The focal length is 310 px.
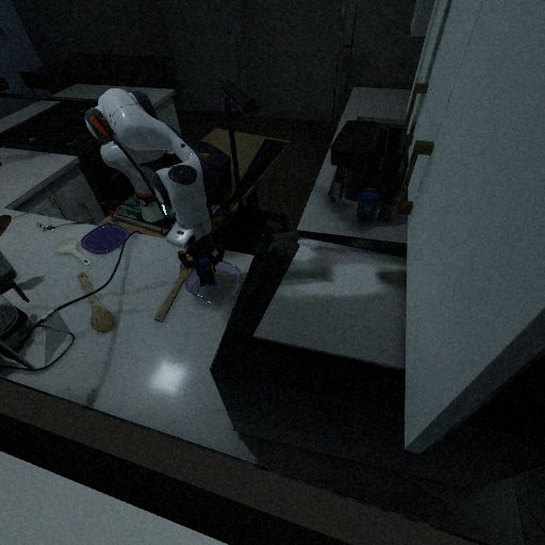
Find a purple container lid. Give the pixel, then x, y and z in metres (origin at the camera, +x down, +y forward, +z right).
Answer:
(96, 245), at (-0.106, 1.220, -0.686)

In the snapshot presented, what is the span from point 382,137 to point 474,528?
137.5cm

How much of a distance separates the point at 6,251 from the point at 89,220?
763 millimetres

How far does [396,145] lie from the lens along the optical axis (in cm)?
142.3

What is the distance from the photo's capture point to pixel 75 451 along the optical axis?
1556mm

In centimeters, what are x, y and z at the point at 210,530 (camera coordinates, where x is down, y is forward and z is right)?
(109.6, 132.9, -26.4)

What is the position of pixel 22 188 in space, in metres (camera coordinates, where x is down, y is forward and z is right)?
(-0.410, 1.536, -1.225)

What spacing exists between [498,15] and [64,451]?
212.2 centimetres

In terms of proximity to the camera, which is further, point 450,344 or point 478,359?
point 450,344

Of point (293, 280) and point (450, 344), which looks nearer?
point (450, 344)

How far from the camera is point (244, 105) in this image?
2.936ft

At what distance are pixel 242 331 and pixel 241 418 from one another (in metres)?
0.241

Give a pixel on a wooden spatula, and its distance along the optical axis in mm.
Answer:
(170, 299), 1015 mm

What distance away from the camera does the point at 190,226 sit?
819mm

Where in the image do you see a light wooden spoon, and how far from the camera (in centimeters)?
(102,311), 99.2 centimeters

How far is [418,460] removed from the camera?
0.587 meters

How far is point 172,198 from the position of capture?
2.532 ft

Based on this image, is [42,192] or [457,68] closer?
[457,68]

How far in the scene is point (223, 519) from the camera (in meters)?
1.352

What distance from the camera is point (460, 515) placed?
620 millimetres
